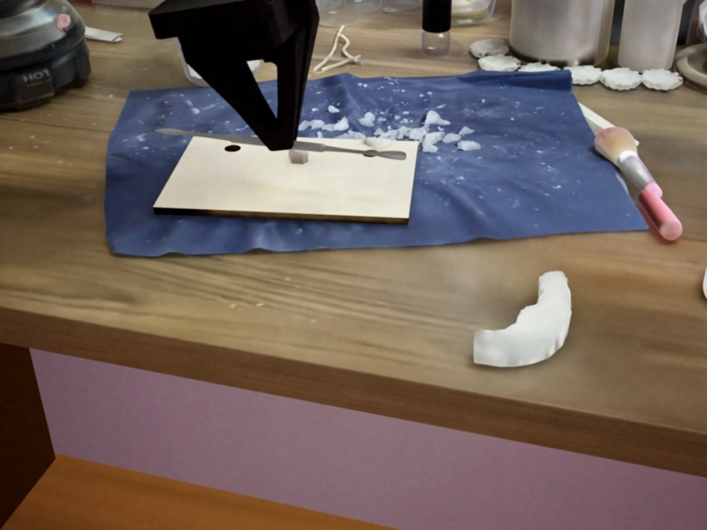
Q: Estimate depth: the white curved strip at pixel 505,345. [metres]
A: Depth: 0.459 m.
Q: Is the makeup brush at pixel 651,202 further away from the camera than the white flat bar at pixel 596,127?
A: Nope.
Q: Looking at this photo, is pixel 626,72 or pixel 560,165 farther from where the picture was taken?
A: Pixel 626,72.
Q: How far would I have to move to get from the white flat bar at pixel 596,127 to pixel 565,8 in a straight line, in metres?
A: 0.114 m
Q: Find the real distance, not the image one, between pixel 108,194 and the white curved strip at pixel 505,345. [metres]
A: Straight line: 0.279 m.
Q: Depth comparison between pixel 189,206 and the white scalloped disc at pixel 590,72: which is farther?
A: The white scalloped disc at pixel 590,72 is farther.
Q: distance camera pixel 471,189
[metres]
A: Estimated at 0.608 m.
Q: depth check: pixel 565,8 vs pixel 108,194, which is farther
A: I'd go with pixel 565,8.
